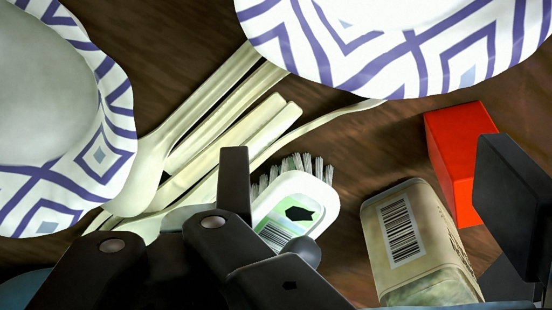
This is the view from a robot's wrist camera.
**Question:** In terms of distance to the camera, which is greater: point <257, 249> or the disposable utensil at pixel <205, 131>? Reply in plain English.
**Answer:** I'd go with the disposable utensil at pixel <205, 131>.

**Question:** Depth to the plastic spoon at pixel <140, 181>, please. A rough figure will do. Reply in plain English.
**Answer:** Roughly 33 centimetres from the viewpoint.

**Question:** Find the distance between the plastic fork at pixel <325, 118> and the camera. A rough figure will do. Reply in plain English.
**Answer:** About 32 centimetres.

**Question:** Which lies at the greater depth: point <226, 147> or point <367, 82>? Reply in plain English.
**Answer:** Point <367, 82>, by depth.

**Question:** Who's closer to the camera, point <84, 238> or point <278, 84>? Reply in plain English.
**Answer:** The nearer one is point <84, 238>.

